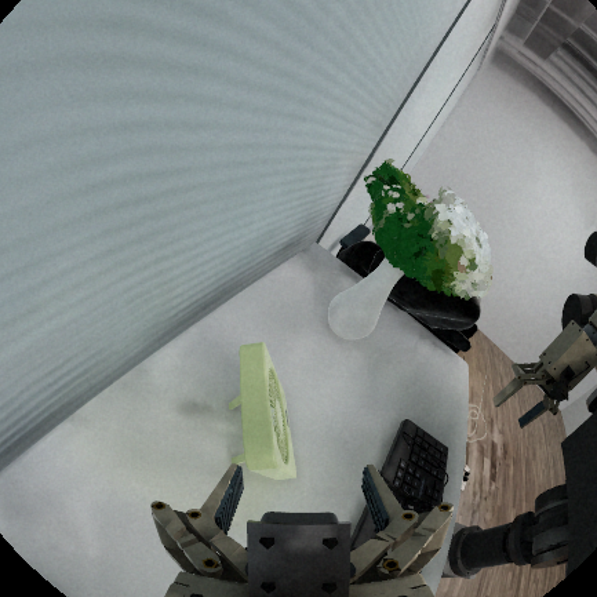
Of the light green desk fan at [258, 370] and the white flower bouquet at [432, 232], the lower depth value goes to the light green desk fan.
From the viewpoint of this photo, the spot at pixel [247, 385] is 0.250 m away.
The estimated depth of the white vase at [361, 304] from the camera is 0.495 m.
